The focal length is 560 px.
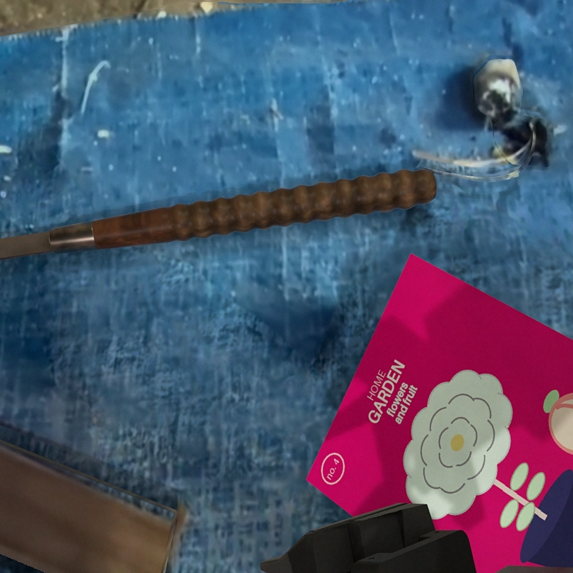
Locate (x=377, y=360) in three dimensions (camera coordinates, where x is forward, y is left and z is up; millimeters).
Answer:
(389, -63, -51)

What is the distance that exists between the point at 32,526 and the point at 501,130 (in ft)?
1.73

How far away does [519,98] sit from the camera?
1.767 feet

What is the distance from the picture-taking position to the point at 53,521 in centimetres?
43.1

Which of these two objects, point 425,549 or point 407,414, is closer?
point 425,549

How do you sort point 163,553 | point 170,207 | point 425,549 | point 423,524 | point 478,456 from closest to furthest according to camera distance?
point 425,549
point 423,524
point 478,456
point 163,553
point 170,207

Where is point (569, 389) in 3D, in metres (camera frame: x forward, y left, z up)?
(0.368, -0.185, -0.067)

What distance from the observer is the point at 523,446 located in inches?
14.28

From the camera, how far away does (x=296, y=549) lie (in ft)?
0.80

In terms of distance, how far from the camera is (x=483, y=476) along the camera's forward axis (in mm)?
362

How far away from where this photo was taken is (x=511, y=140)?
53.2 centimetres

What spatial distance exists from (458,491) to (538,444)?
0.195 feet

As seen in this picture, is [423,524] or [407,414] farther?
[407,414]

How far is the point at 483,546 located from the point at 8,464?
355 mm

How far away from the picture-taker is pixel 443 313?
0.39 meters

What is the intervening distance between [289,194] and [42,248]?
8.79 inches

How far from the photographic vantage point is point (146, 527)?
42.8 cm
